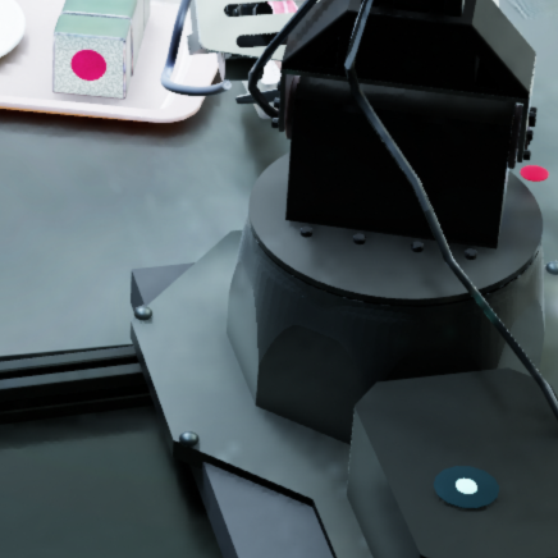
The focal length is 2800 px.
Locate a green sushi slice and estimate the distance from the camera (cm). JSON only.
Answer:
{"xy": [122, 8], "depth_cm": 143.6}

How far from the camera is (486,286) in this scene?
1132 millimetres

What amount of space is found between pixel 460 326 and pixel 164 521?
15.0cm

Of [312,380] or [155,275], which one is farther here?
[155,275]

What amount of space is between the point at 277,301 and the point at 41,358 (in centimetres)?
13.0

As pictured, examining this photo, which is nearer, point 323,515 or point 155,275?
point 323,515

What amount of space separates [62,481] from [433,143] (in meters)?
0.216

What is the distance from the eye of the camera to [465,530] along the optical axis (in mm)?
1052

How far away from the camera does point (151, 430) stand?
1218 mm

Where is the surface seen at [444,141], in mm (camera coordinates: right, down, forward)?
(67, -55, 1128)

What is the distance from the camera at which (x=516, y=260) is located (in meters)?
1.148

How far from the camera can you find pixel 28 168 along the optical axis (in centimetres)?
138.1

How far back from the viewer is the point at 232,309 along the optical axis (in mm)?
1204

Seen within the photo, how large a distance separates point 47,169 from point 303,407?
10.69 inches

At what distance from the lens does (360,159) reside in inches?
44.87

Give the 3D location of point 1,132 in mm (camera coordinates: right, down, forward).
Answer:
(-140, -74, 1407)

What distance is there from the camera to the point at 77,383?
47.74 inches

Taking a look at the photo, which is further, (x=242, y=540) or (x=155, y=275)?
(x=155, y=275)
